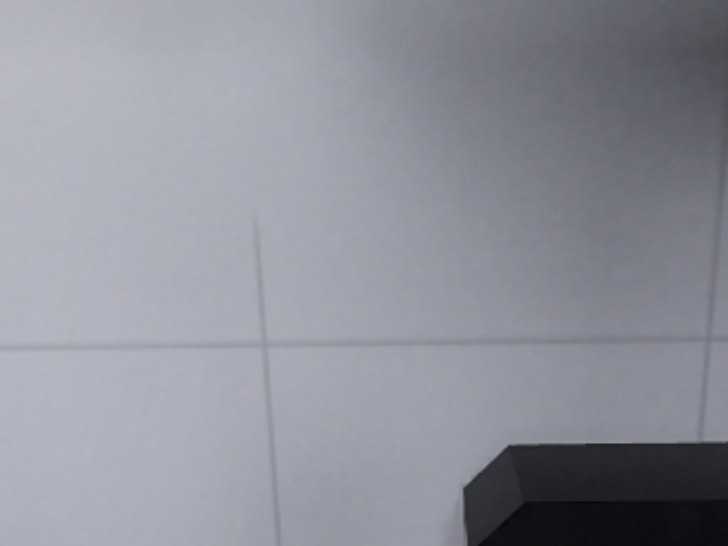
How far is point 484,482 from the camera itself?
0.929m

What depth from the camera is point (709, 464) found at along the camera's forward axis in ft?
2.809

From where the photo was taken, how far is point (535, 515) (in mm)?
764

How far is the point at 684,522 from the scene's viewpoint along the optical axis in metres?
0.747
